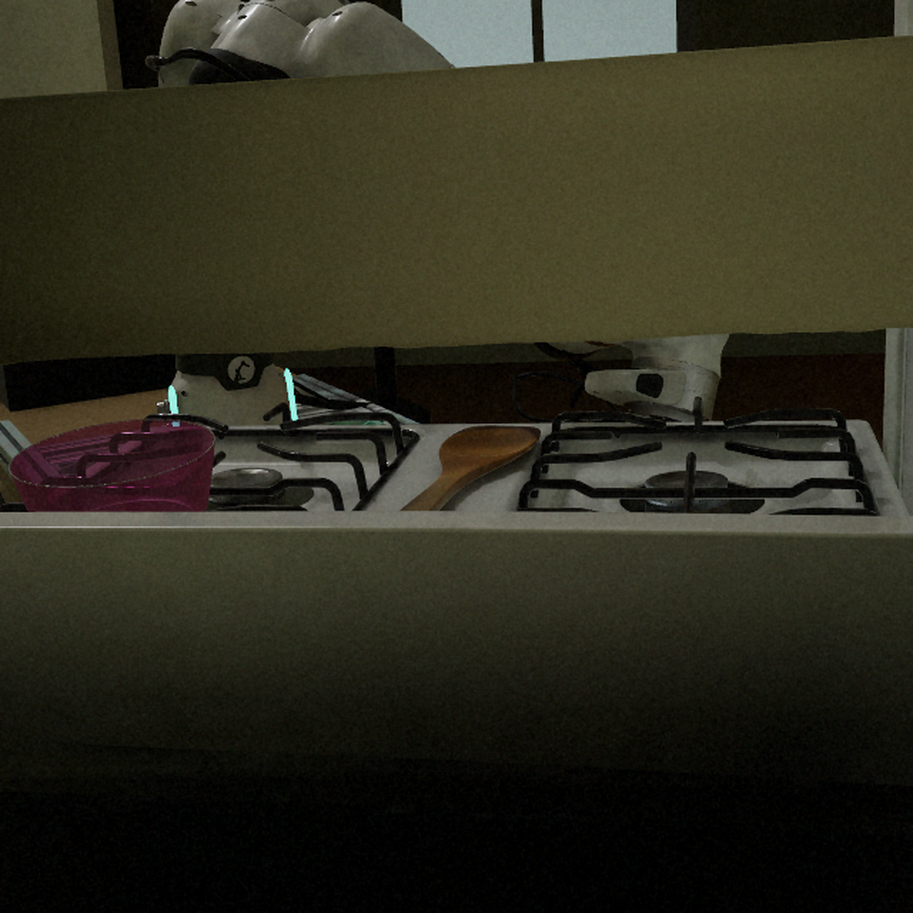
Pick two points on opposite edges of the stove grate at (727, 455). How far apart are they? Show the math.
Physical size ~ 20.8 cm
Edges: (540, 453), (860, 457)
Apparent size = sqrt((860 - 540)**2 + (457 - 453)**2) = 320 px
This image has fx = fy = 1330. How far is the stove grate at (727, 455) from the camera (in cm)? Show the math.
Distance = focal length * physical size / apparent size = 1330 * 20.8 / 320 = 86.5 cm
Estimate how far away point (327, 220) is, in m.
0.475
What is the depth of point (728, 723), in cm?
52.6
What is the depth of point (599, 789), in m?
0.549
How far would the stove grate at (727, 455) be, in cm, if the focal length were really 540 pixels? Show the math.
Distance = focal length * physical size / apparent size = 540 * 20.8 / 320 = 35.1 cm
